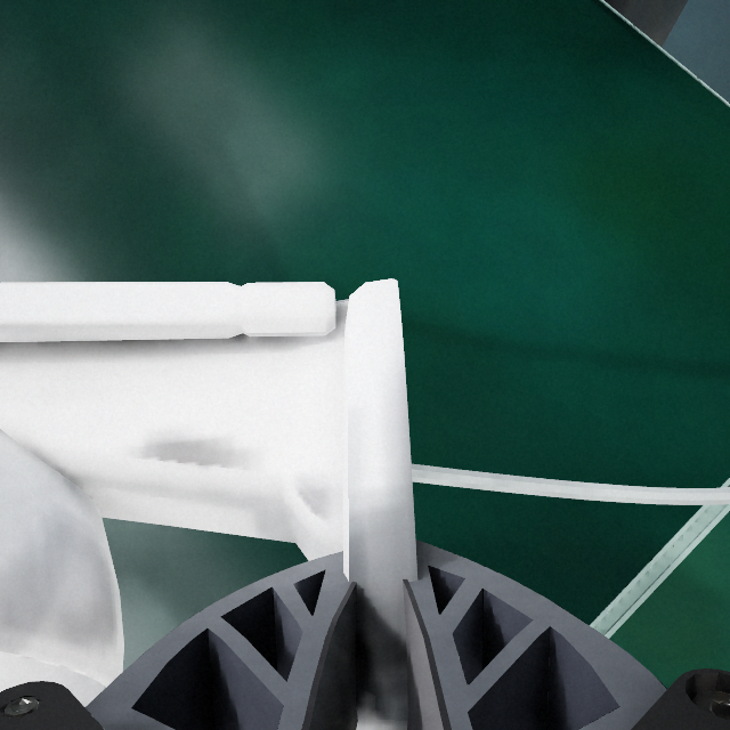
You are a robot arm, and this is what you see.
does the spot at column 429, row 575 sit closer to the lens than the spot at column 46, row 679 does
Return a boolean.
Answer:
True
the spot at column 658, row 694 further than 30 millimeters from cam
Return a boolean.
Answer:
True
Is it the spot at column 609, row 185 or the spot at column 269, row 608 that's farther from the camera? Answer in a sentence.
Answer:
The farther one is the spot at column 609, row 185.
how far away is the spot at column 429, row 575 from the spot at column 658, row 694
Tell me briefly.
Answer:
roughly 35 millimeters
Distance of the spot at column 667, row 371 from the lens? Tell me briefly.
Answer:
Somewhere near 239 millimeters.
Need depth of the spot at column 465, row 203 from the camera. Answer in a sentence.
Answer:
It's roughly 254 millimeters from the lens.
